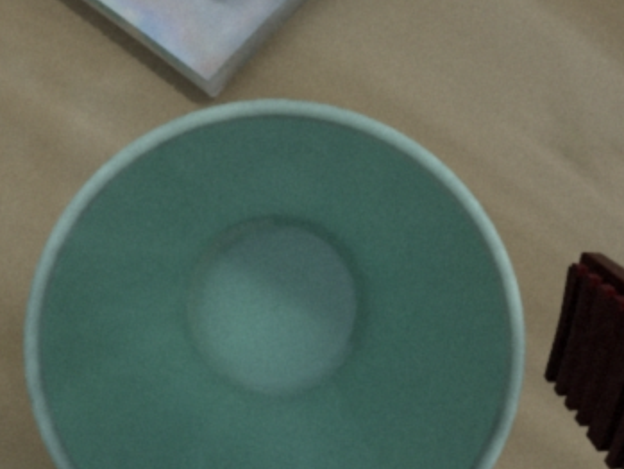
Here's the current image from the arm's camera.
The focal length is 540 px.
[request] The point at (151, 244): more than 30 cm from the lens or not?
[reply] No.
[request] What distance separates the light green cup at (252, 421) from the camera (centimetres)? A rough figure will do. Tell me briefly.
[reply] I'd say 15 cm.
[request] Tell me the distance from the camera to the point at (455, 457). I need it in centimetres. A rough figure will do. Tell me briefly.
[reply] That's 8 cm.
[request] how far away is the point at (227, 466) from the camera in this shot
I need it in centimetres. A rough figure will do. Tell me briefly.
[reply] Maybe 11 cm.
[request] which is deeper the point at (113, 430) or the point at (151, 389)
Tell me briefly.
[reply] The point at (151, 389) is the farther one.
[request] Please compute the straight-line distance between the point at (227, 466) and the light green cup at (252, 421). I need it in centimetres. A rough figure will do. Tell me briefly.
[reply] 3 cm
[request] Between the point at (322, 172) and the point at (363, 315), which is further from where the shot was taken? Tell me briefly.
[reply] The point at (363, 315).
